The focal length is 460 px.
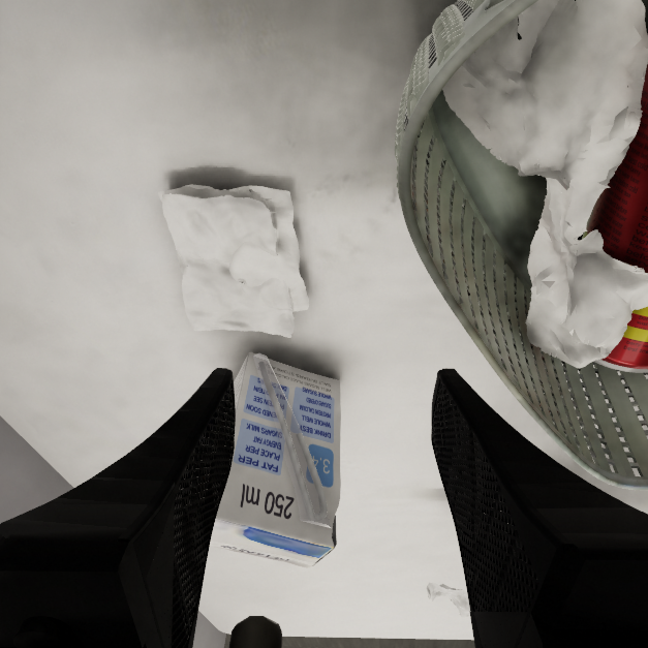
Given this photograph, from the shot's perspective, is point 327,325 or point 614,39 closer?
point 614,39

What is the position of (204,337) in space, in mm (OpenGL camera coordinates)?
(-74, -8, -284)

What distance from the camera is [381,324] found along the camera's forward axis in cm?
26.9

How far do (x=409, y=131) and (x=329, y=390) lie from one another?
0.701 ft

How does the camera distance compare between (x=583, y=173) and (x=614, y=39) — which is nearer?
(x=614, y=39)

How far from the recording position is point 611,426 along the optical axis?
0.710 ft

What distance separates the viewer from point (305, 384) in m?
0.29

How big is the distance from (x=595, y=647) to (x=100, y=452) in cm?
39.3

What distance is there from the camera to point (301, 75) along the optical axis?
180 millimetres

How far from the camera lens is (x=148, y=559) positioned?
0.231ft

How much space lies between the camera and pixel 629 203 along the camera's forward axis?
0.539 ft

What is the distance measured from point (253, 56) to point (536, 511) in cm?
17.8

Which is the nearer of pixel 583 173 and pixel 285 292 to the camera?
pixel 583 173

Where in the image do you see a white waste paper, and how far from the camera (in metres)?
[232, 278], 0.239 metres

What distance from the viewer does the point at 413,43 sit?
0.561 ft

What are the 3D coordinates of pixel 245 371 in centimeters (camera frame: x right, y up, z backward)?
(-4.7, -2.9, -27.7)

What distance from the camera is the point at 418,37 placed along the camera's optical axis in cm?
17.0

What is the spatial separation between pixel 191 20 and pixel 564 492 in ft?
0.62
